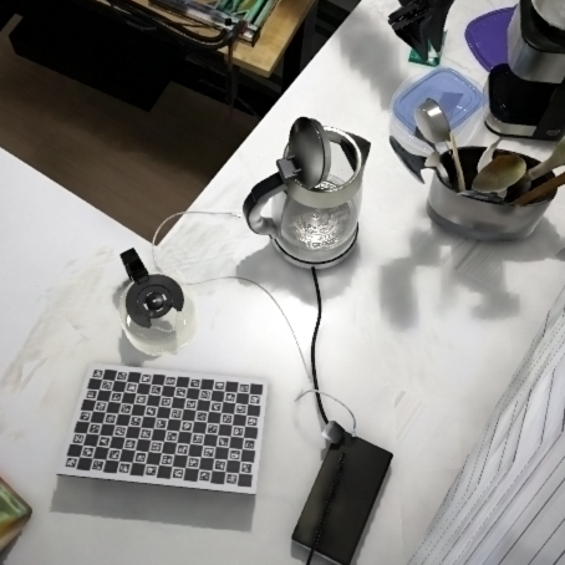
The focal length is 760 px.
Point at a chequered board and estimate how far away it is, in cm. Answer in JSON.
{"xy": [117, 415], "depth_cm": 118.9}
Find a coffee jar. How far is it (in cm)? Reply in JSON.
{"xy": [144, 310], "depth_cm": 120.4}
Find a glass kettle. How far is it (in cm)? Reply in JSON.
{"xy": [319, 196], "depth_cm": 114.3}
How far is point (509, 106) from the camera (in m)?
1.432
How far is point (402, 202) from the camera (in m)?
1.398
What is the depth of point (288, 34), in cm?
180.8
